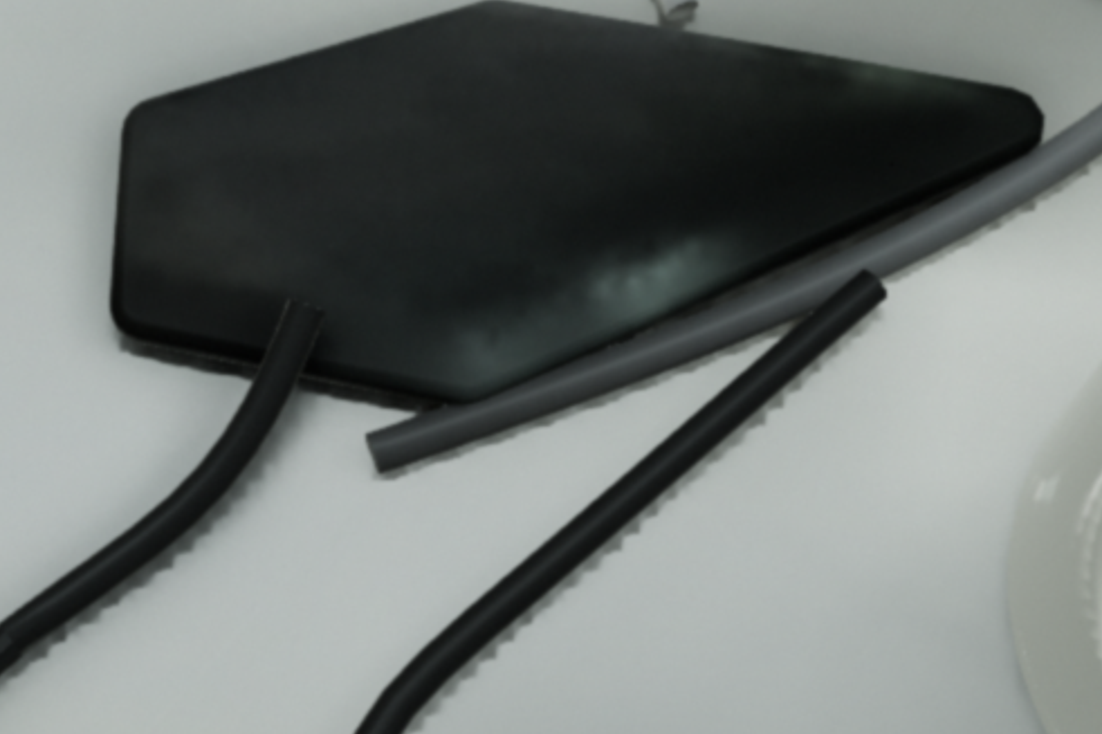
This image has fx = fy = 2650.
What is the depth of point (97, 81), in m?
0.428
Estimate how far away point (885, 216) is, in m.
0.416
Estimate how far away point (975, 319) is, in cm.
41.5
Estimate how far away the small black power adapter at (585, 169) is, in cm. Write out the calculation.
True size ≈ 13.4 cm
Opposite edges: (110, 309), (922, 71)
Size in pixels = sqrt((922 - 110)^2 + (309 - 71)^2) = 846 px
Depth = focal length * true size / size in pixels = 2650 * 13.4 / 846 = 42.0 cm
